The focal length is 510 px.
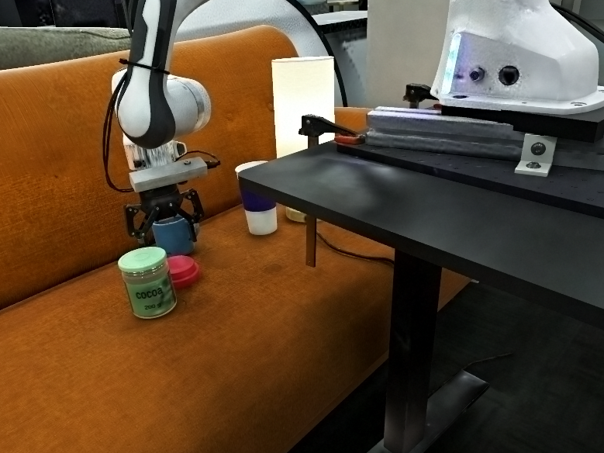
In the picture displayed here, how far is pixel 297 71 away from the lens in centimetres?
112.4

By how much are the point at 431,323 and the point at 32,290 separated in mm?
802

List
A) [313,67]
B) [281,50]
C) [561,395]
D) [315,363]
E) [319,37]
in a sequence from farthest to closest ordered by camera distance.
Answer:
[319,37]
[281,50]
[561,395]
[313,67]
[315,363]

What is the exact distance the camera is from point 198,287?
3.301ft

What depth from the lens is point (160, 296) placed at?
90.1cm

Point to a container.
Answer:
[157,295]

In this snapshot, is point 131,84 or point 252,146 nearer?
point 131,84

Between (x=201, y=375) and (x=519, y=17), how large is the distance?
2.125ft

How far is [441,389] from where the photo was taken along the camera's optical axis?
4.114 feet

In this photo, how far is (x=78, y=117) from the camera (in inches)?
43.43

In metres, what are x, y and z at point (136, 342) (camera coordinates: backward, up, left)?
(-0.849, -0.195, 0.279)

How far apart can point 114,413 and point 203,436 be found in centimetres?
13.1

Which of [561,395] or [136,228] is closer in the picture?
[136,228]

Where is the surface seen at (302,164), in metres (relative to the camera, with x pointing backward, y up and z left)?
(-0.718, 0.086, 0.001)

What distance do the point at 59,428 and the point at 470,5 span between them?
0.770 metres

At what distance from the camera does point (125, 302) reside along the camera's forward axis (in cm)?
97.7

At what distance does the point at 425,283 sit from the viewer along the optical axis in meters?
0.907

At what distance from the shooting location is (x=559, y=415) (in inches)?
49.96
